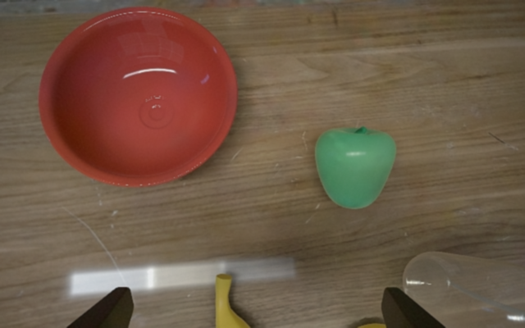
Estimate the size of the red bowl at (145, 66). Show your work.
Actual size ≈ 16.1 cm
Edge pixels: (38, 96), (237, 96)
Size in the image = 237 - 38 = 199 px
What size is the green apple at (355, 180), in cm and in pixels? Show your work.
Actual size ≈ 7.6 cm
Edge pixels: (355, 127), (355, 209)
Size in the image = 209 - 127 = 82 px
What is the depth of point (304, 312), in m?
0.277
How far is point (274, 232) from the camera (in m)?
0.288
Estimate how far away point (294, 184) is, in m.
0.299
